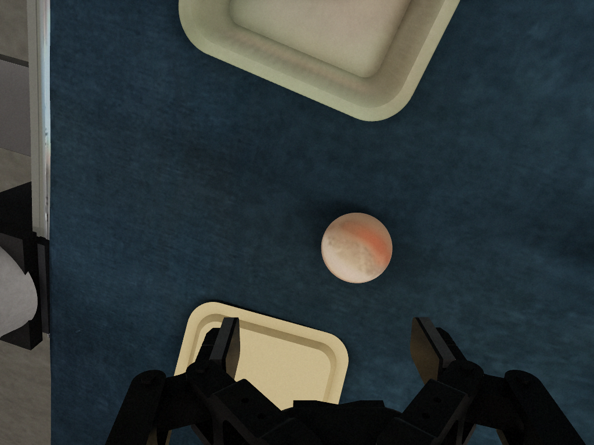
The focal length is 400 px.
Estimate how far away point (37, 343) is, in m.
0.54
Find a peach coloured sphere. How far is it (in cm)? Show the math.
Position in the image: (352, 252)
Endpoints: (356, 212), (356, 283)
Size in the image = 283 − 212 = 71 px
True size ≈ 6.2 cm
Depth = focal length × true size ÷ size in the image = 400 × 6.2 ÷ 71 = 34.9 cm
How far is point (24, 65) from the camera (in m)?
0.42
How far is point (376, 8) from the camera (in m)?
0.31
